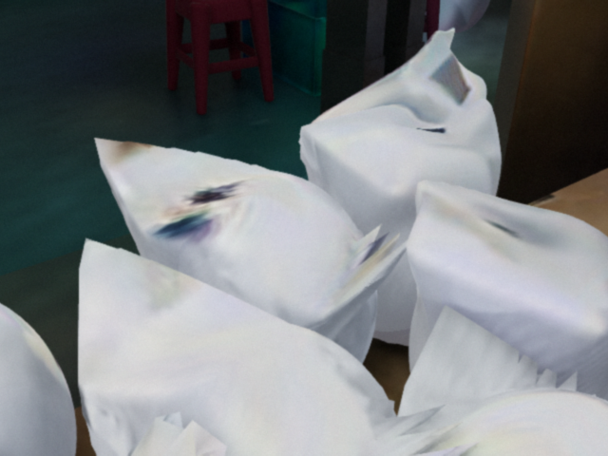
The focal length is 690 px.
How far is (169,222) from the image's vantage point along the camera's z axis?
0.452 meters

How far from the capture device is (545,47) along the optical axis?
75.38 inches

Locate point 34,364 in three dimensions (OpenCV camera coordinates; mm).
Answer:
(-150, 76, 389)

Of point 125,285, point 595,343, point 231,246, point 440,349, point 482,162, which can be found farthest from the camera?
point 482,162

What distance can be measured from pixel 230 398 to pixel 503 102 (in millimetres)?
2227

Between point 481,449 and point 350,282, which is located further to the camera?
point 350,282

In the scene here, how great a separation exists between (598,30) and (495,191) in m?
1.560

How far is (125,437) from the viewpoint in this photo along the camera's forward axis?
333 millimetres

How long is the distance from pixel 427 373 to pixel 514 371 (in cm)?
4.8

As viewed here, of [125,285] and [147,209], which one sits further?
[147,209]

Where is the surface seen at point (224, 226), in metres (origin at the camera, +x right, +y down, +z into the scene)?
(-0.050, -0.001, 0.438)

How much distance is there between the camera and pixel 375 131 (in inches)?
19.18

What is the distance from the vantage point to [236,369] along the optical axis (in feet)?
1.070

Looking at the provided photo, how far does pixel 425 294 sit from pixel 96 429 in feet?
0.595

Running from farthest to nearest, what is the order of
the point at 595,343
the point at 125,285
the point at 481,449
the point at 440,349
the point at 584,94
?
the point at 584,94 → the point at 125,285 → the point at 440,349 → the point at 595,343 → the point at 481,449

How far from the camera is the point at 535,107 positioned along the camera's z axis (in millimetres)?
2009

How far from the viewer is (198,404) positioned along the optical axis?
31.6 centimetres

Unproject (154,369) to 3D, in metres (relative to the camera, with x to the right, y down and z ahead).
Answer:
(-0.074, 0.070, 0.343)

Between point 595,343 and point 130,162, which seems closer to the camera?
point 595,343

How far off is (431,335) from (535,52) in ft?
5.778

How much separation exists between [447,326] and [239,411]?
0.402ft

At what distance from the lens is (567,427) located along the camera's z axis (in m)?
0.294

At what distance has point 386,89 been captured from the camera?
585 mm
